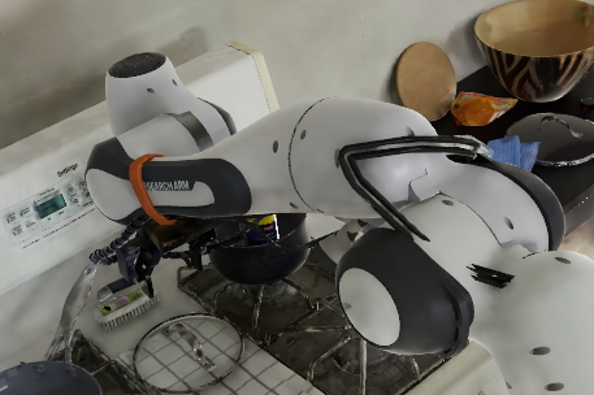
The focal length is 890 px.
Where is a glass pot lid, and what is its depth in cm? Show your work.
Position in the image: (165, 348)
Edges: (134, 353), (243, 353)
Size in pixels = 243 - 134 = 109 px
Real size ~ 16.6 cm
Distance from the camera = focal length * real size / size in pixels = 890 * 16.6 / 109 = 135.5 cm
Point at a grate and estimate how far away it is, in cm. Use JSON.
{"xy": [272, 330], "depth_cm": 130.2}
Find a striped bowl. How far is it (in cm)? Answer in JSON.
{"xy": [547, 60], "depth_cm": 192.3}
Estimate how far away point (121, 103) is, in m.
1.023
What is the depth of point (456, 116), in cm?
203.7
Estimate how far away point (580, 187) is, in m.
1.816
